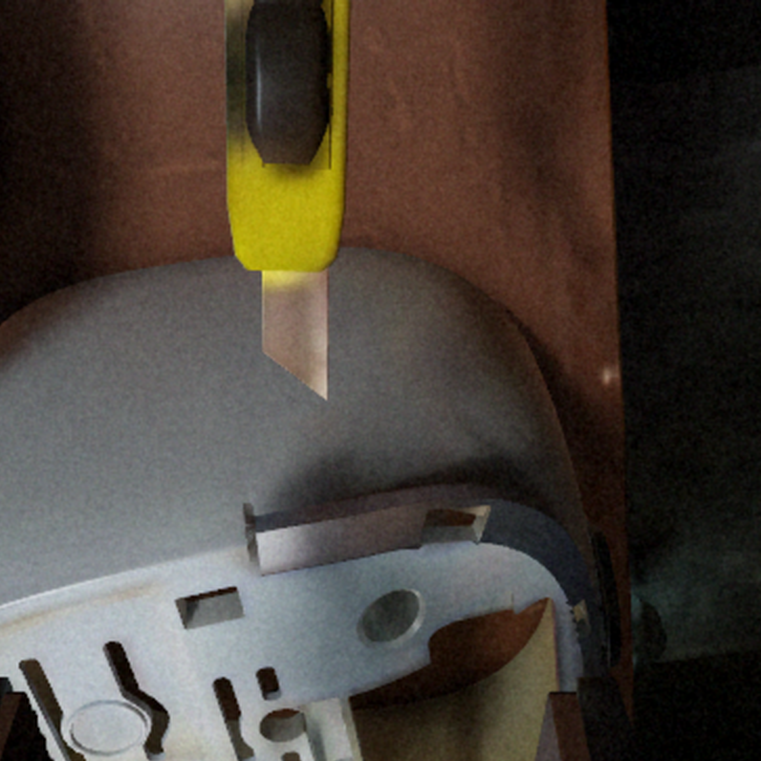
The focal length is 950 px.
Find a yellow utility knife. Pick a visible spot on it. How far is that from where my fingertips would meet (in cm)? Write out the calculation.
Where the fingertips would meet: pixel (298, 705), depth ~ 11.5 cm
Yellow utility knife: pixel (275, 72), depth ~ 11.4 cm
Ahead = object depth - fingertip depth = 11.4 - 11.5 = -0.1 cm
Right of the fingertips ~ -0.3 cm
Down from the fingertips ~ -7.6 cm
Distance = sqrt(ahead**2 + right**2 + down**2) = sqrt((-0.1)**2 + (-0.3)**2 + (-7.6)**2) = 7.6 cm
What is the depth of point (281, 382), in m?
0.23
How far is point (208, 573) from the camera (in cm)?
19.1
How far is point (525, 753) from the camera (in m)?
0.35
